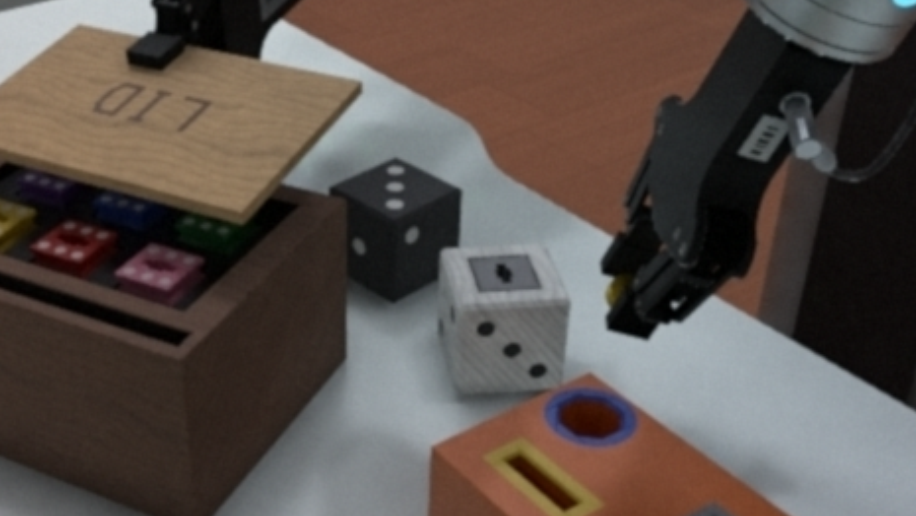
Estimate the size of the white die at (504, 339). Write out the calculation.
True span ≈ 6.4 cm
Endpoints: (504, 246), (504, 391)
Span in the image = 391 − 246 = 145 px
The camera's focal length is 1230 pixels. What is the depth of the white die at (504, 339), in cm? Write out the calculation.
Distance = focal length × true span / span in the image = 1230 × 6.4 / 145 = 54.3 cm
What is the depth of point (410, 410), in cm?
53.3
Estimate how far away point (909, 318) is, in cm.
83.6
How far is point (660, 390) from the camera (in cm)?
54.1
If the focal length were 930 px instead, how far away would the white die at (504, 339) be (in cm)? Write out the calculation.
Distance = focal length × true span / span in the image = 930 × 6.4 / 145 = 41.0 cm
